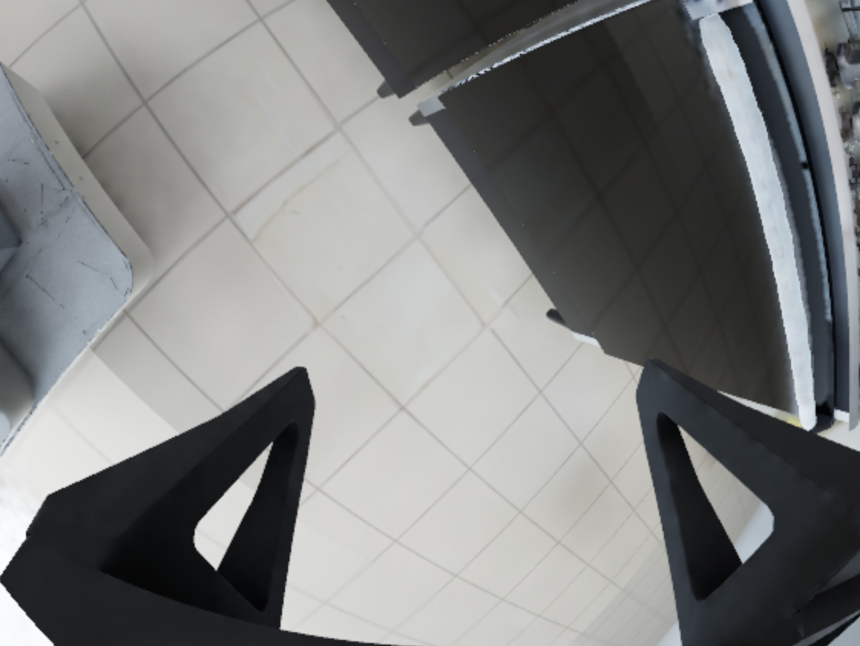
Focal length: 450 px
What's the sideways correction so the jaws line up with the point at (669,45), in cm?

Right: 20.1 cm

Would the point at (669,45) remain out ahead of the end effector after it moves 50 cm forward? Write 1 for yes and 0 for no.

0

